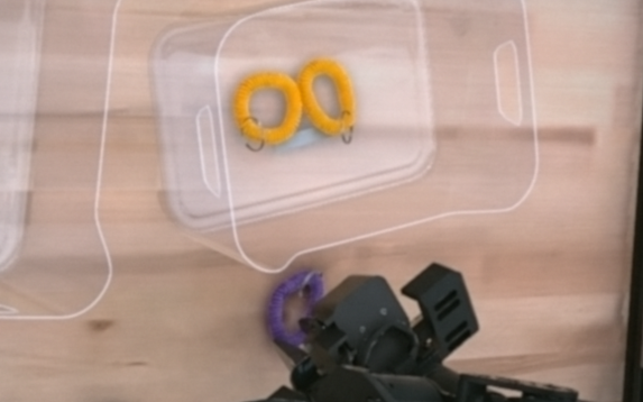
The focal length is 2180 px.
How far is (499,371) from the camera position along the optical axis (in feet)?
5.52

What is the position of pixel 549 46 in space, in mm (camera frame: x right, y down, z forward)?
(174, -118, 1674)

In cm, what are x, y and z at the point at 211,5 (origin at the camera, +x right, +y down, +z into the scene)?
(-7.6, -13.4, 149.9)

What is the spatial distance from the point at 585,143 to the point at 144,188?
0.40 m

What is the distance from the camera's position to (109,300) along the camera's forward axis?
1480 millimetres

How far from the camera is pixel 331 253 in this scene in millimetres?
1580

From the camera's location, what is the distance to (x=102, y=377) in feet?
4.87

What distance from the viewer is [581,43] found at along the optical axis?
5.551ft

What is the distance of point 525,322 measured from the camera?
1.69 metres

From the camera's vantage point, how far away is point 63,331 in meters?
1.46

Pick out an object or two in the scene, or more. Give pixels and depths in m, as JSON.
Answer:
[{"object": "clear plastic box", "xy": [285, 202], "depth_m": 1.549}, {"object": "yellow spring keychain", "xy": [273, 136], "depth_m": 1.523}]

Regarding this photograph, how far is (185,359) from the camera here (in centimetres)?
152.0
